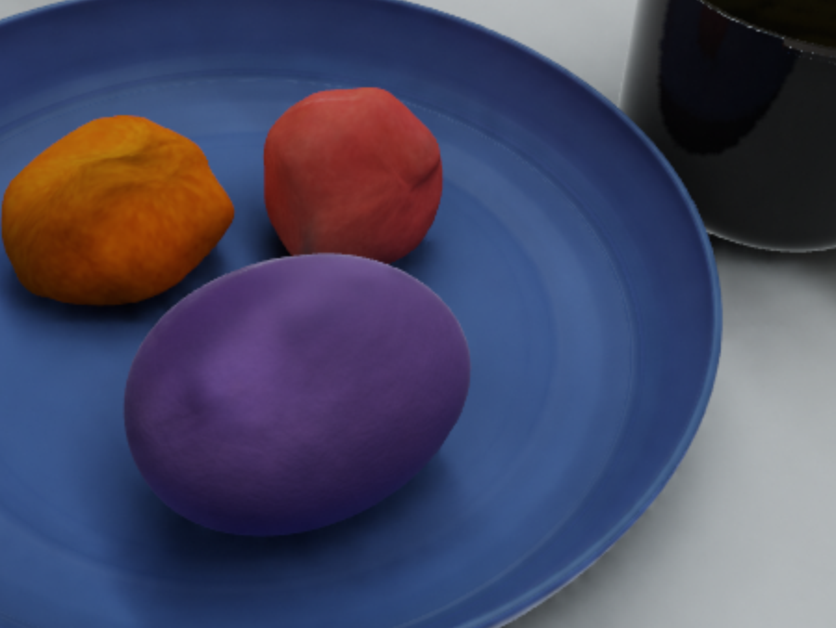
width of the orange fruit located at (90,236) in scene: 2 inches
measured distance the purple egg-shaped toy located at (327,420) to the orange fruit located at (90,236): 4 inches
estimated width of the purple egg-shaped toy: 3 inches
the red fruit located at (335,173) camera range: 12 inches
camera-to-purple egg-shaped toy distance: 9 inches
